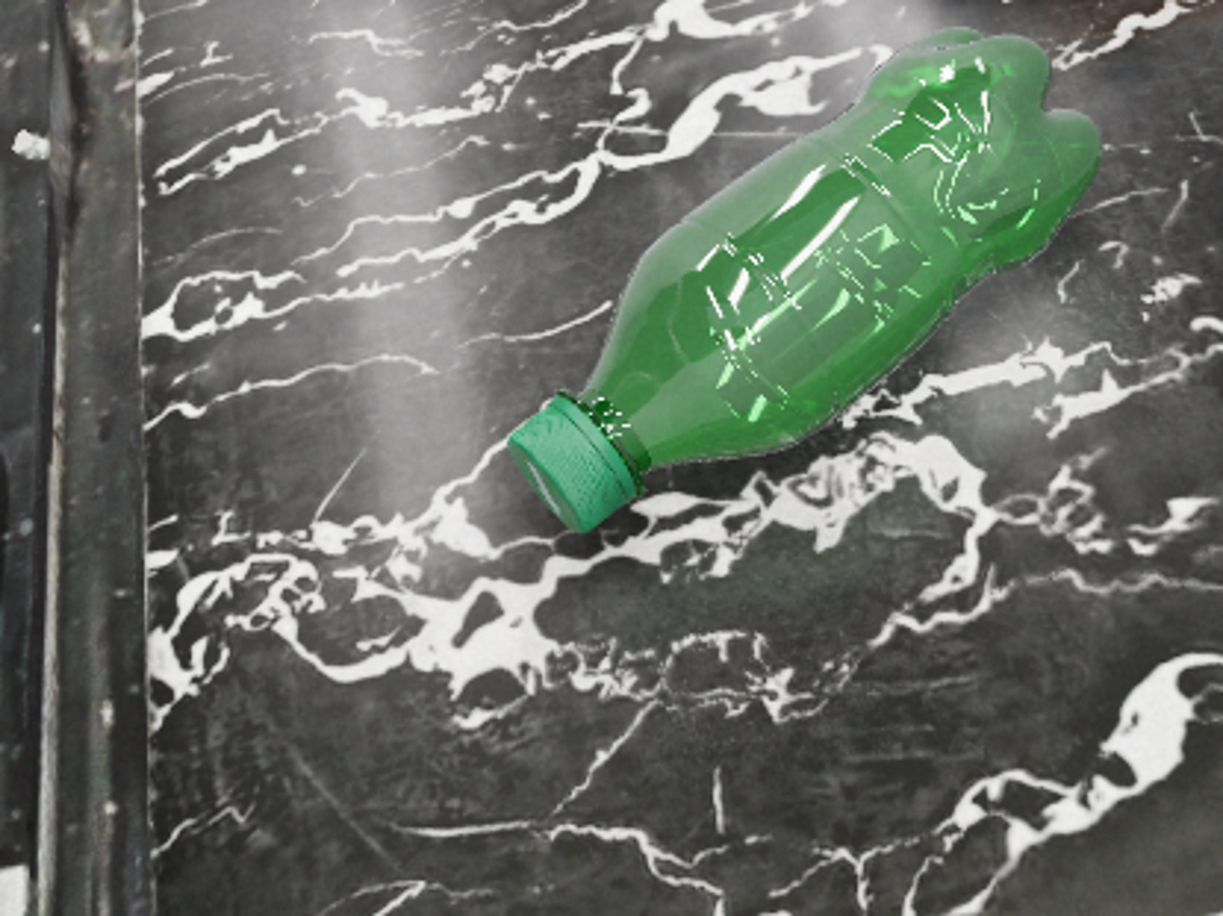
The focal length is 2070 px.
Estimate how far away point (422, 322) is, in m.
0.584
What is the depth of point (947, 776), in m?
0.454
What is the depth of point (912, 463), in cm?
50.7
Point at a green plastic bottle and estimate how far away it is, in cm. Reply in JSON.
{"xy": [867, 257], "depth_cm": 48.4}
